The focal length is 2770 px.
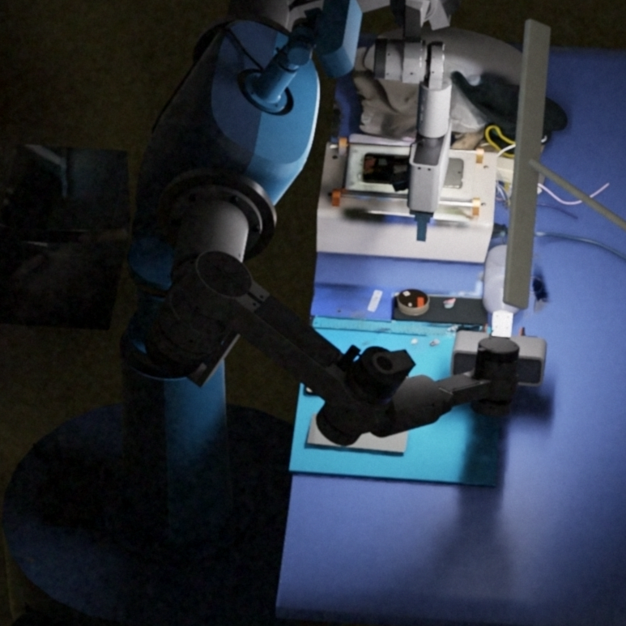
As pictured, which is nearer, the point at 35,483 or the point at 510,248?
the point at 510,248

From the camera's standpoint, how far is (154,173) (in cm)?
399.4

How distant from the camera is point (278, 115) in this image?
396.0 cm

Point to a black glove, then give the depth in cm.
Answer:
(504,110), 456.2 cm

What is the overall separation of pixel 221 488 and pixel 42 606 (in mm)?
346

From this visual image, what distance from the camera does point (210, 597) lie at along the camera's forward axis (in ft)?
14.569

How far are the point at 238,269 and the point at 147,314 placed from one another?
1.804 ft

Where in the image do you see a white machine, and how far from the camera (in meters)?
[350,202], 4.359 meters

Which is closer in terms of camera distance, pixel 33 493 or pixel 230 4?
pixel 230 4

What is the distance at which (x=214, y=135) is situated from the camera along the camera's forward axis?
386.1cm

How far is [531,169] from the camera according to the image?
391.1 centimetres

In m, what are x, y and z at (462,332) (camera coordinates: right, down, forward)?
(0.224, 0.029, 4.140)

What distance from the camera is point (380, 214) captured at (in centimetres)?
434.0

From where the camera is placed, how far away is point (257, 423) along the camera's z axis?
4.729 metres

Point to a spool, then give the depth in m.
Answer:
(407, 298), 4.299 m

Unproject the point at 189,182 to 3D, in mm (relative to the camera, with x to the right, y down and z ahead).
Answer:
(-172, -181, 3855)

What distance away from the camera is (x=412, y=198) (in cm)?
412.0

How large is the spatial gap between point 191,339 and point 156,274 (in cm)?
43.7

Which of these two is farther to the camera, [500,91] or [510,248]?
[500,91]

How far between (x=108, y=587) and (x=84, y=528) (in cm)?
13.6
